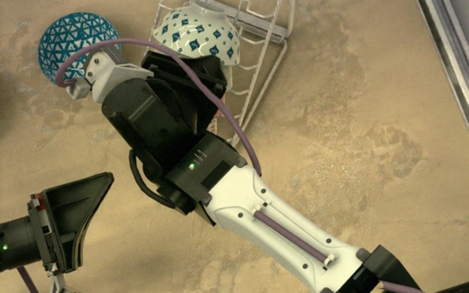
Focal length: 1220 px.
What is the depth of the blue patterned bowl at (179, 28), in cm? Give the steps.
True size ≈ 10.3 cm
Edges: (161, 20), (239, 40)
Size in pixels = √((239 − 161)² + (40 − 20)²) = 81 px
Depth = focal length × true size ÷ size in pixels = 1220 × 10.3 ÷ 81 = 155.1 cm
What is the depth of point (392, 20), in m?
1.735
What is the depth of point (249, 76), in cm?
172.1
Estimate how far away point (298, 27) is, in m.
1.742
